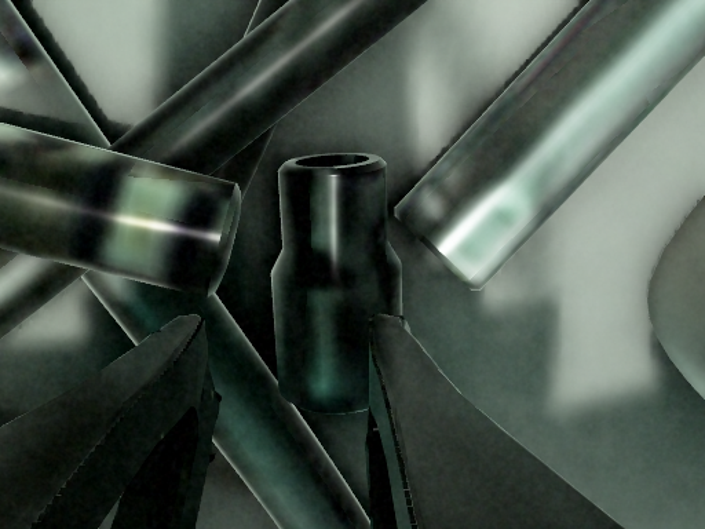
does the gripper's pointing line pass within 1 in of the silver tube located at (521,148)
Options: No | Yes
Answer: No
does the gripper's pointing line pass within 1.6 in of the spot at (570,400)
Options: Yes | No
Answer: No
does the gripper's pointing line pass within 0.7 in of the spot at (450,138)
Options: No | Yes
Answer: No
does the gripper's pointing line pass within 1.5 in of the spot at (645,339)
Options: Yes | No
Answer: No
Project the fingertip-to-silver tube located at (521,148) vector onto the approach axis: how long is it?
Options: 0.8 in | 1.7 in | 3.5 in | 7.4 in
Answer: 0.8 in
